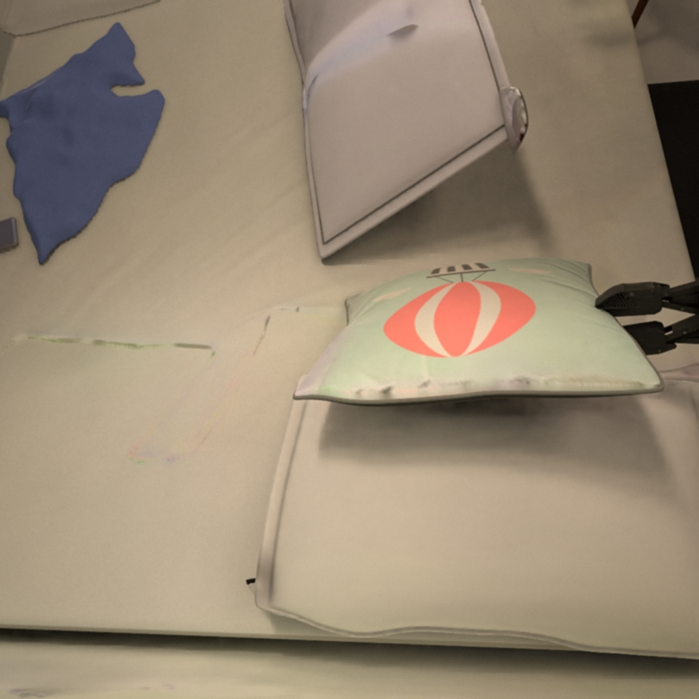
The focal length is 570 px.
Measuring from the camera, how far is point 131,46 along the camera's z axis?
1.385 m

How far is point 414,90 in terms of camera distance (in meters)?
0.992

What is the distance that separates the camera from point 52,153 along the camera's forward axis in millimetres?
1300

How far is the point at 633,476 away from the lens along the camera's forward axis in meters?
0.754

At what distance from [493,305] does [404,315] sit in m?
0.125

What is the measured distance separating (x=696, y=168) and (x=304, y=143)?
930mm

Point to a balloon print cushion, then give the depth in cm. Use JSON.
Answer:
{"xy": [530, 332], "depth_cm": 70.1}

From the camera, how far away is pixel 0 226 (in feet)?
4.127

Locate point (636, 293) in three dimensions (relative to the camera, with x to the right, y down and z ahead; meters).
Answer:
(0.369, -0.072, 0.737)

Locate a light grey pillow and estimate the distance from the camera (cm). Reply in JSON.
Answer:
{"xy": [370, 142], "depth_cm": 103.3}

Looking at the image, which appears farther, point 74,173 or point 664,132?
point 664,132

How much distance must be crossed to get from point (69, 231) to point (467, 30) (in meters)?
0.887

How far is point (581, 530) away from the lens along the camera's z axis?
2.393 feet

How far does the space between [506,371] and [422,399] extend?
104 mm

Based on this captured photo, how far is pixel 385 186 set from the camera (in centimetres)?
101.8

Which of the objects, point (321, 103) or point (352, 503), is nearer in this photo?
point (352, 503)

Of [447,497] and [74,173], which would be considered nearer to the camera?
[447,497]

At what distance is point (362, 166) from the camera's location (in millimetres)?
1040

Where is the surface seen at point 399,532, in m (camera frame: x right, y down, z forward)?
(0.066, 0.241, 0.754)
